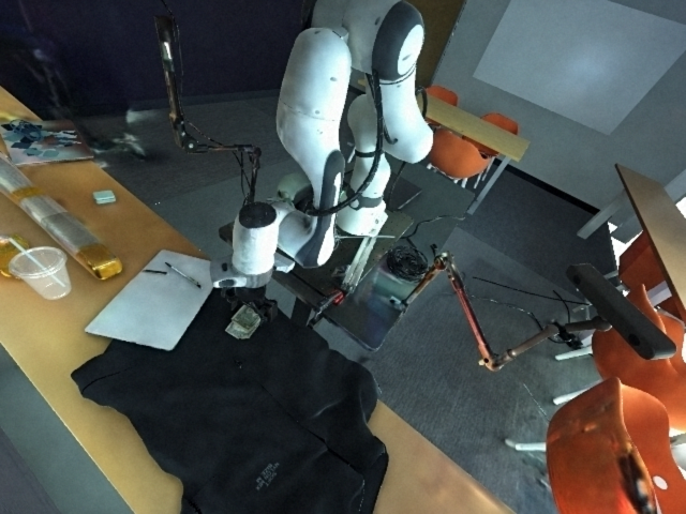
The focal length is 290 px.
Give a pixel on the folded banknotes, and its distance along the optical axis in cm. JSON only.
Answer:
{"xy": [242, 322], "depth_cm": 77.8}

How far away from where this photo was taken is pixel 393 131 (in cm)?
71.4

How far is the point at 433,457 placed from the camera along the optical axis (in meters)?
0.689

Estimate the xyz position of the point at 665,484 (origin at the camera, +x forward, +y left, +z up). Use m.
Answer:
(1.165, -1.288, -0.911)

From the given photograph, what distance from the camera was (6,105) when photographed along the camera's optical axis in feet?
3.930

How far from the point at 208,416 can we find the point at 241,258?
344 millimetres

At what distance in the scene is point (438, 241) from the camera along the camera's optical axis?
1.190 m

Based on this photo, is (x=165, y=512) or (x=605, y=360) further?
(x=605, y=360)

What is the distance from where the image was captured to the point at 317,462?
610 millimetres

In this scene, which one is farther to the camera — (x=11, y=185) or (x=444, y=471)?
(x=11, y=185)

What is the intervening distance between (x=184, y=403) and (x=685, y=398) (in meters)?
2.027

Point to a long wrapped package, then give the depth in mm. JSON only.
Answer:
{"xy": [17, 184], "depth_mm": 848}

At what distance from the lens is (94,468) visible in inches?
41.22

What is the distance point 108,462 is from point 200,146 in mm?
679

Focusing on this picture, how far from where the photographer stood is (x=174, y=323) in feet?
2.395

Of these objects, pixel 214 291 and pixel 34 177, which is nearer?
pixel 214 291

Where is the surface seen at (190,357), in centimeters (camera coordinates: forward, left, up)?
(69.5, 36.4, -23.9)

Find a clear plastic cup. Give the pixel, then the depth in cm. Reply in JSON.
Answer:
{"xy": [49, 284], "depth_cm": 66.8}

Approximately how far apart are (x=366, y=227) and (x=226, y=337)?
0.531 m

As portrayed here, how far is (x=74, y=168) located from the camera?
3.431 ft

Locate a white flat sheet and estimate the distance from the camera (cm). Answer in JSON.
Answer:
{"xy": [164, 319], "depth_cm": 73.3}
